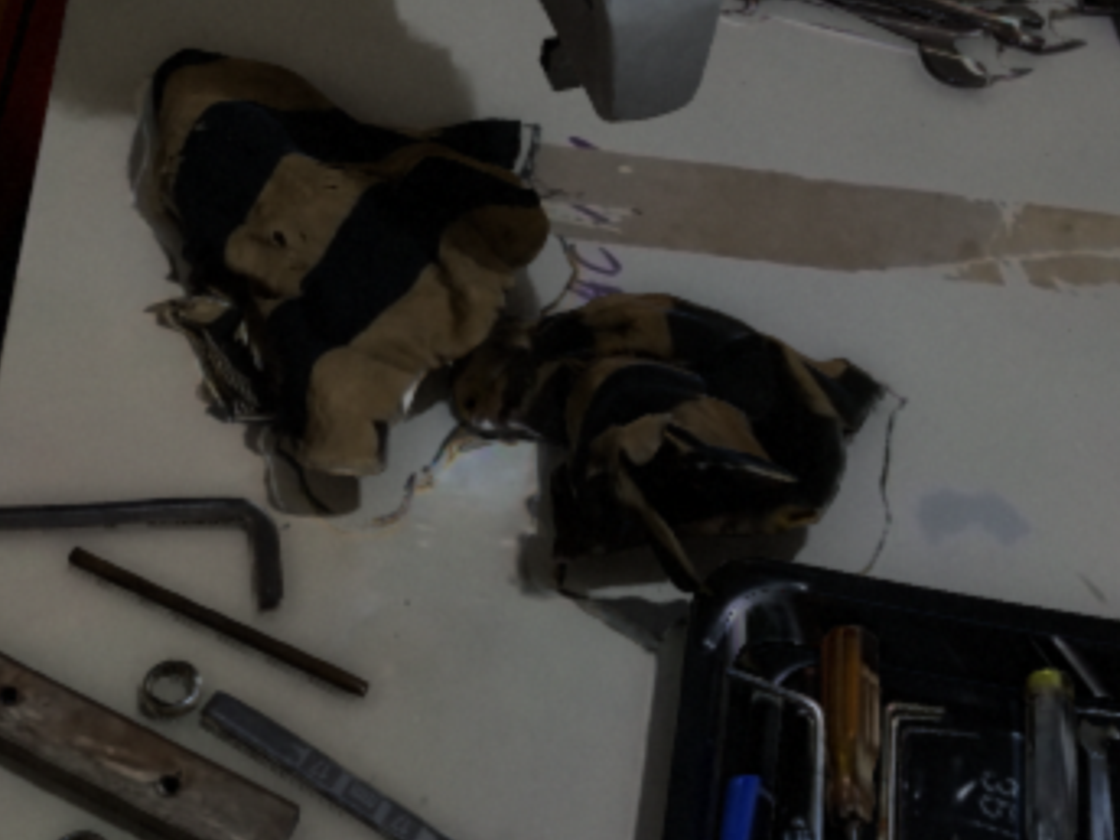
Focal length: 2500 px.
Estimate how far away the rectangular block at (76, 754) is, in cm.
87.9
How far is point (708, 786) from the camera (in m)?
0.925
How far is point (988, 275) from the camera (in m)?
1.142
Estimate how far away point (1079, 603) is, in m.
1.047
